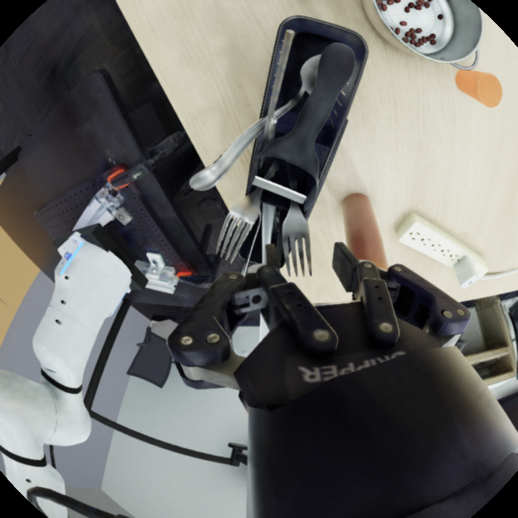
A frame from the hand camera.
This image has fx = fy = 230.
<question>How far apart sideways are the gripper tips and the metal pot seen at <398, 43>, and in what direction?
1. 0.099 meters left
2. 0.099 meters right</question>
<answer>2. 0.099 meters right</answer>
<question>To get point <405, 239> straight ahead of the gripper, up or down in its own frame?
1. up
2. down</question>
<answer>2. down</answer>
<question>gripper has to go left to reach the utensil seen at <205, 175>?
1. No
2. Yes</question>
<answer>2. Yes</answer>
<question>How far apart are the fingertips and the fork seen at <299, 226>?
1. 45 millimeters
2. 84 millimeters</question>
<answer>1. 45 millimeters</answer>
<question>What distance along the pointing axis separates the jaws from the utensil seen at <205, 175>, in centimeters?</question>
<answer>0.7 centimeters</answer>
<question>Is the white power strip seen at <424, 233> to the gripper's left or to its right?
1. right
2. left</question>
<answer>1. right</answer>
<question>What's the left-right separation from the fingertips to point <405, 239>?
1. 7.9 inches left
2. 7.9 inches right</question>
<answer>2. 7.9 inches right</answer>
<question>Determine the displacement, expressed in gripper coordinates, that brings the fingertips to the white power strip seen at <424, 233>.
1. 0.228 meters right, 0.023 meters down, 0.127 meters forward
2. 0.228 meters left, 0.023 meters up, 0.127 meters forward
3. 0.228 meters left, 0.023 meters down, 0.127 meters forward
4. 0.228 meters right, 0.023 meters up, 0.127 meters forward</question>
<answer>1. 0.228 meters right, 0.023 meters down, 0.127 meters forward</answer>
